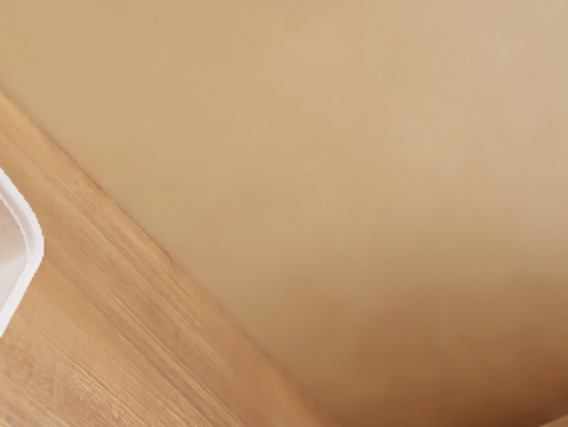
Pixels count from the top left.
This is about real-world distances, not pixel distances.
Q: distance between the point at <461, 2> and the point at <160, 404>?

~314 mm

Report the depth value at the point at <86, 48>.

~616 mm

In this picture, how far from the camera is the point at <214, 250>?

~735 mm

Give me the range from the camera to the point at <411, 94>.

~663 mm

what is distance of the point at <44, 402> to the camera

~504 mm

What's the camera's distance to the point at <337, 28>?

~624 mm

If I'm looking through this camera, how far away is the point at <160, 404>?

~610 mm

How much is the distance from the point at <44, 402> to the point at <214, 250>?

~251 mm

